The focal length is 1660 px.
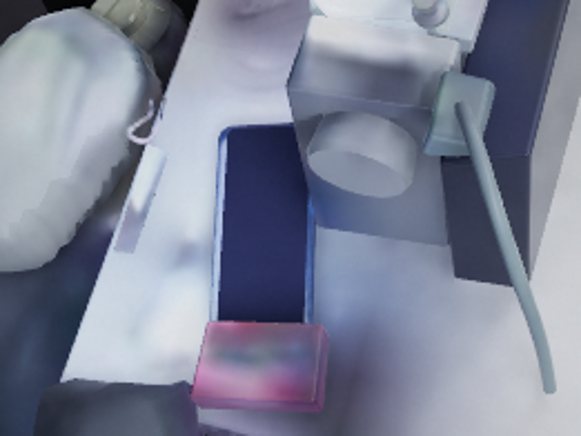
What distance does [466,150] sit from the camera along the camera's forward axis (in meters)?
1.009

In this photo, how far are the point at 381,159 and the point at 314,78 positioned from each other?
66mm

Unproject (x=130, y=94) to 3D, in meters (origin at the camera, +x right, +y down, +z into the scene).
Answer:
(-0.124, -0.095, 1.282)

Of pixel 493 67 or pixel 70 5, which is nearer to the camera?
pixel 493 67

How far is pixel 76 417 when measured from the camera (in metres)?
1.150

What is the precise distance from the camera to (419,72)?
1.037 meters

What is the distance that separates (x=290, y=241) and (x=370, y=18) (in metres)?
0.233

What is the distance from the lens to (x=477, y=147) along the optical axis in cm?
98.4

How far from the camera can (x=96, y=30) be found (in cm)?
130.7

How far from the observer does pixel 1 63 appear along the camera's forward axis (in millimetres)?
1297

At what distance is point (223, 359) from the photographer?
1.176 meters

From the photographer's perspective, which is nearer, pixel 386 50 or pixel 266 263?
pixel 386 50

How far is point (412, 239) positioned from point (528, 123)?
23.2cm

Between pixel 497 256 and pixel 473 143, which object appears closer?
pixel 473 143

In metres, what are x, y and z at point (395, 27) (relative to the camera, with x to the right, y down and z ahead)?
(0.066, -0.119, 1.050)

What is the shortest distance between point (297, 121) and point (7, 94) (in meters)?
0.297

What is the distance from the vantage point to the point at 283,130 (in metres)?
1.265
